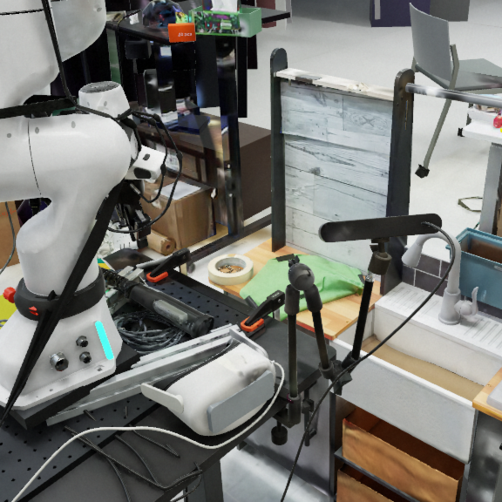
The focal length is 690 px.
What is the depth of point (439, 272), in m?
1.58
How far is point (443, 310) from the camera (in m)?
1.51
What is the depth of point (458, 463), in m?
1.63
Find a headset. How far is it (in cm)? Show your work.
Position in the image: (212, 403)
Endpoints: (175, 414), (268, 355)
Size in pixels = √((268 − 175)² + (414 − 355)²) = 110 px
Physical size ≈ 16.7 cm
Depth = focal length × physical size ÷ size in pixels = 690 × 16.7 ÷ 110 = 104.8 cm
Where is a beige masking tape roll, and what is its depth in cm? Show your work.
Position in the image: (240, 260)
Endpoints: (208, 269), (253, 269)
Size in pixels = 253 − 208 = 45 px
Physical size ≈ 11.2 cm
Depth = focal length × physical size ÷ size in pixels = 690 × 11.2 ÷ 45 = 171.7 cm
